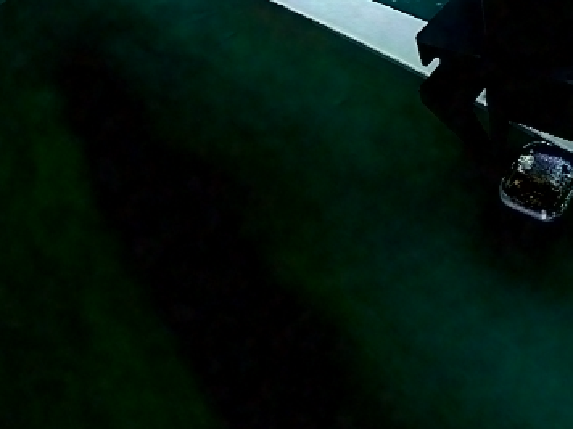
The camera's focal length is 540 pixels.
Quick one: depth of the spot at 105,415 (millimetres)? Just the number.
Answer: 268
Is the spot at 144,212 more remote from the camera than the spot at 266,298?
Answer: Yes.
Give an estimate of the distance between the spot at 105,415 and the spot at 393,147. [millimetres] Just the number.
Answer: 229
Could you estimate how far the spot at 393,147 is from the camera (millimetres)? Just the number.
Answer: 326
How far away from the viewer does the spot at 419,172 sit (millimetres)? Just the number.
Answer: 306
